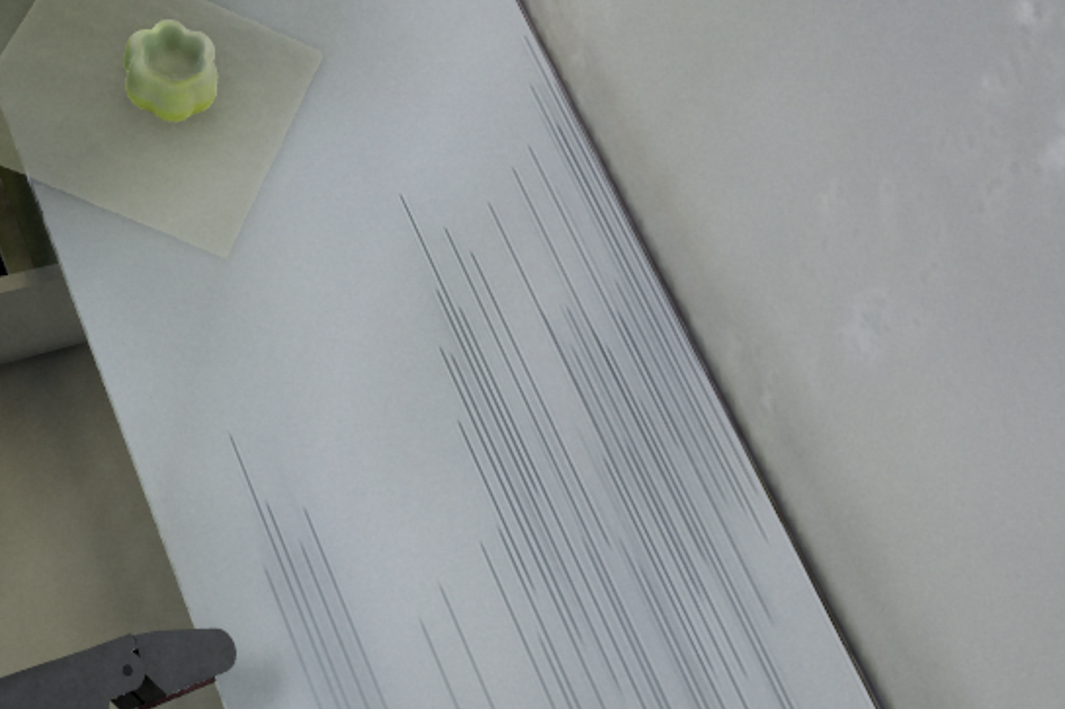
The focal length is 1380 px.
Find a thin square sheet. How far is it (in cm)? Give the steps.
Pixel: (40, 102)
Edges: (9, 40), (273, 158)
Span in pixels = √((273 - 9)² + (158 - 40)²) = 289 px
Actual span ≈ 16.1 cm
Depth = focal length × actual span / span in pixels = 1380 × 16.1 / 289 = 76.9 cm
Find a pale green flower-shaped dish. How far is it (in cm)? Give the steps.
Pixel: (174, 71)
Edges: (170, 20), (170, 121)
Span in pixels = 121 - 20 = 101 px
Actual span ≈ 5.7 cm
Depth = focal length × actual span / span in pixels = 1380 × 5.7 / 101 = 77.9 cm
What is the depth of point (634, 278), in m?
0.85
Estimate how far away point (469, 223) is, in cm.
83.3
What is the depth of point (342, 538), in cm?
72.7
